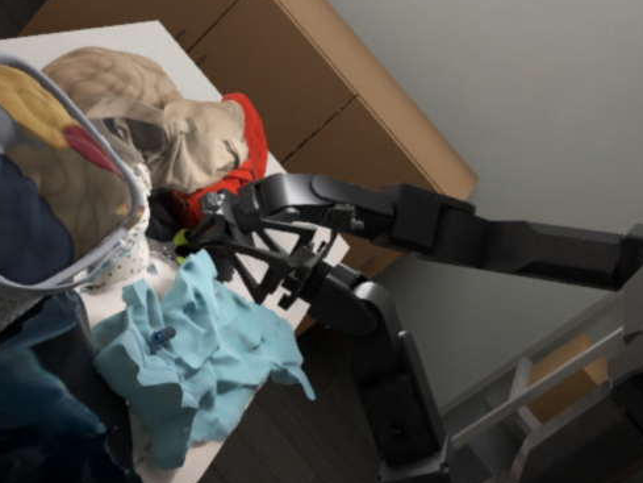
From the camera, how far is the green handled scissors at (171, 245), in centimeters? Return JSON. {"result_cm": 149.6}
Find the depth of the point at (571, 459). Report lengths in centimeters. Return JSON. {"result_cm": 109.3}
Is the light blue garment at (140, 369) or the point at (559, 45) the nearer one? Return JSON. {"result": "light blue garment at (140, 369)"}
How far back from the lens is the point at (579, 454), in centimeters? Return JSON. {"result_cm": 109.0}
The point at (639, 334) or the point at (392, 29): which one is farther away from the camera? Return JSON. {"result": "point at (392, 29)"}
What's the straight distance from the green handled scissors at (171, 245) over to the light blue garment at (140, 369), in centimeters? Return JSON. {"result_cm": 37.4}
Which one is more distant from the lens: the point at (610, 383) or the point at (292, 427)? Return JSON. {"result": "point at (292, 427)"}
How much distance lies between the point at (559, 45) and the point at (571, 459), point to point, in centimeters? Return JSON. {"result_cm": 203.4}
